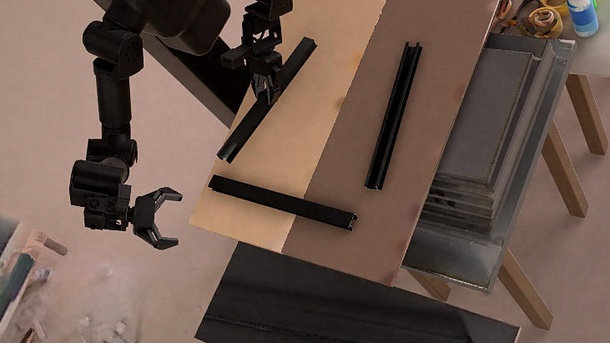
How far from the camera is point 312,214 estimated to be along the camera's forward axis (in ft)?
7.062

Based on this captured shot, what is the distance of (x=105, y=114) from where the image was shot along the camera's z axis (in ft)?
7.490

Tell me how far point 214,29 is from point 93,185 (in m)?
0.616

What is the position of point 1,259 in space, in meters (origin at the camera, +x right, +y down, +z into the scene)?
(-1.308, 0.377, 3.781)

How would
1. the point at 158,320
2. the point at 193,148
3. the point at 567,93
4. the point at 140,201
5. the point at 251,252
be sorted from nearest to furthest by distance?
the point at 140,201, the point at 251,252, the point at 567,93, the point at 158,320, the point at 193,148

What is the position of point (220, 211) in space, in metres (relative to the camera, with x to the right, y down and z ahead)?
(-0.220, 0.105, 2.306)

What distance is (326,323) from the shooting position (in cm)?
225.6

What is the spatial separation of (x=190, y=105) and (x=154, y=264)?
2.410ft

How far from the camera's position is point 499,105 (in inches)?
83.11

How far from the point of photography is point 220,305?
2416mm

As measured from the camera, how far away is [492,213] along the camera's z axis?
2.083m

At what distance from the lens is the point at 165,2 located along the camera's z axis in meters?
2.229

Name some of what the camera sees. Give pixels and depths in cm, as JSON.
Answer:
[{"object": "blue glue bottle", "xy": [586, 10], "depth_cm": 224.4}, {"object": "brown sheet", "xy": [453, 37], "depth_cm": 222.9}]

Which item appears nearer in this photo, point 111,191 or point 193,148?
point 111,191

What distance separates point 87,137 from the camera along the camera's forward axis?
404.7cm

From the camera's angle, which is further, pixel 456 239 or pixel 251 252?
pixel 251 252

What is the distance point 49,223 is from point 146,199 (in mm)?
2012

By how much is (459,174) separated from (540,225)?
3.203 feet
